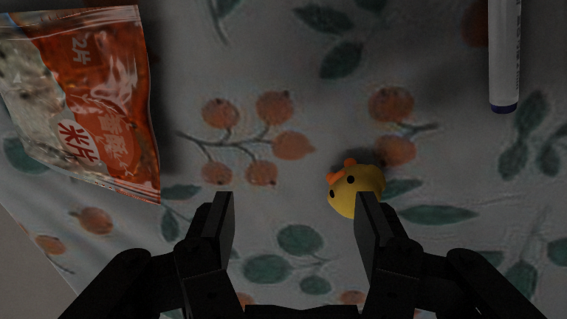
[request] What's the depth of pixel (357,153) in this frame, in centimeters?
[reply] Estimated at 23.9 cm.
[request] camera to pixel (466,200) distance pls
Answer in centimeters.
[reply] Roughly 24.7 cm from the viewpoint.
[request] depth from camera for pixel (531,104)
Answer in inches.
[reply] 8.4 in.
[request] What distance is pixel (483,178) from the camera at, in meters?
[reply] The depth is 0.240 m.
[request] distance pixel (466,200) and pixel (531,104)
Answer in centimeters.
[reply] Approximately 6.6 cm.
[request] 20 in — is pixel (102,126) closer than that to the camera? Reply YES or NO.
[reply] YES
